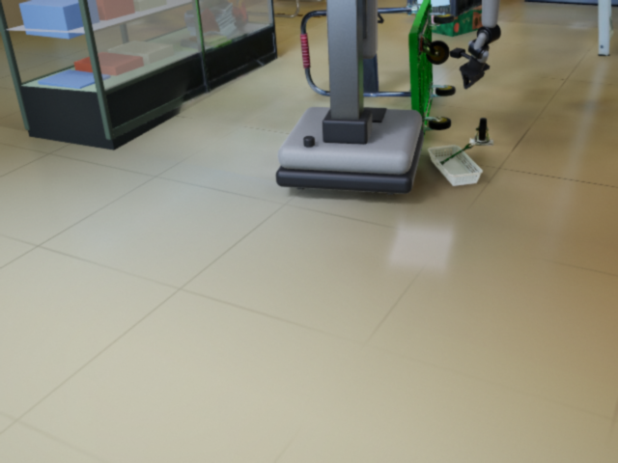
[INFO] the caster at pixel [435, 51] distance from lens (metres): 2.77
[INFO] camera depth of the white plastic basket at pixel [460, 171] (metres): 2.69
[INFO] the surface at [79, 401] z distance from camera (metres): 1.66
[INFO] depth at the surface at [41, 403] (metres): 1.67
[INFO] the green platform cart at pixel [420, 70] depth (metres): 2.85
[INFO] the surface at [218, 302] or the surface at [464, 44] farther away: surface at [464, 44]
[INFO] the surface at [338, 25] camera distance (metres): 2.29
[INFO] distance from the green platform cart at pixel [420, 70] to the white plastic basket at pixel [460, 171] (metres): 0.47
